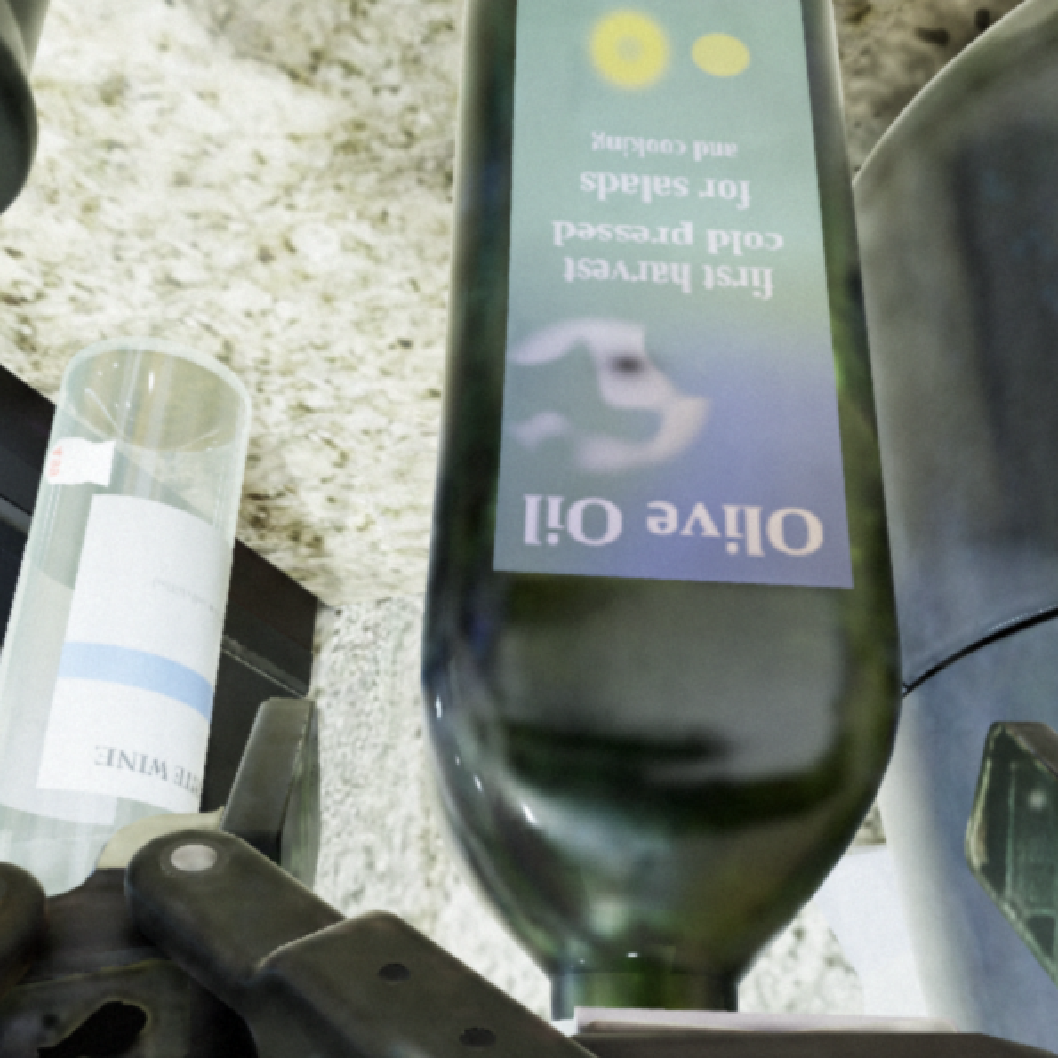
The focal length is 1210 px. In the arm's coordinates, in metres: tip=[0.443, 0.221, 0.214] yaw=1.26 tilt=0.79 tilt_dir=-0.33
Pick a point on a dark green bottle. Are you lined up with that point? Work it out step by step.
Dark green bottle: at (687, 317)
Spot straight below the gripper: above the picture
Gap right in the picture ≈ 0.009 m
Gap up in the picture ≈ -0.002 m
Picture right, in the arm's axes = (cos(yaw), sin(yaw)) = (cos(1.26), sin(1.26)) = (0.306, 0.952)
Picture up, in the arm's axes = (-sin(yaw), cos(yaw)) = (-0.952, 0.306)
Move = gap right × picture right + gap up × picture up = 0.009 × (0.306, 0.952) + (-0.002) × (-0.952, 0.306) = (0.005, 0.008) m
Goal = tip + move = (0.443, 0.221) + (0.005, 0.008) = (0.448, 0.229) m
Length of the move = √(0.005² + 0.008²) = 0.009 m
Lined up (within 0.02 m)? 0.009 < 0.02, so yes
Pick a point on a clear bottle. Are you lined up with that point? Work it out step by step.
Clear bottle: at (109, 489)
Spot straight below the gripper: above the picture
Gap right in the picture ≈ -0.147 m
Gap up in the picture ≈ -0.208 m
Picture right, in the arm's axes = (cos(yaw), sin(yaw)) = (cos(1.26), sin(1.26)) = (0.306, 0.952)
Picture up, in the arm's axes = (-sin(yaw), cos(yaw)) = (-0.952, 0.306)
Move = gap right × picture right + gap up × picture up = -0.147 × (0.306, 0.952) + (-0.208) × (-0.952, 0.306) = (0.153, -0.204) m
Goal = tip + move = (0.443, 0.221) + (0.153, -0.204) = (0.596, 0.017) m
Length of the move = √(0.153² + (-0.204)²) = 0.255 m
Lined up (within 0.02 m)? 0.255 ≥ 0.02, so no
